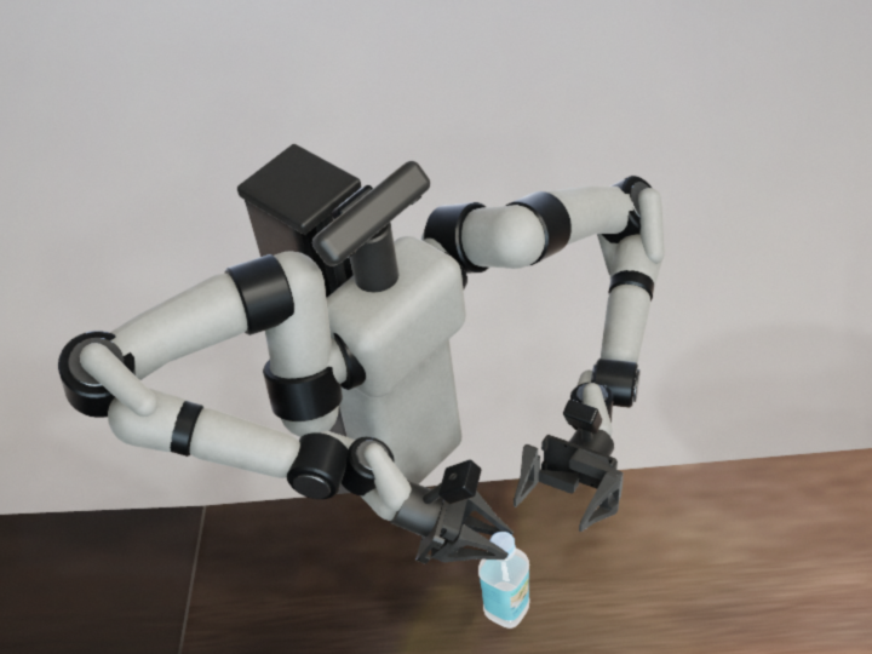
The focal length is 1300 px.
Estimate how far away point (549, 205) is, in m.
1.729
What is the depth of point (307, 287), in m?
1.601
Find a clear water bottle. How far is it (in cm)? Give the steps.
Pixel: (514, 591)
Endpoints: (482, 587), (529, 587)
Apparent span = 529 − 482 = 47 px
True span ≈ 6.3 cm
Distance = focal length × true span / apparent span = 1300 × 6.3 / 47 = 174.3 cm
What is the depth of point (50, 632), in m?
1.835
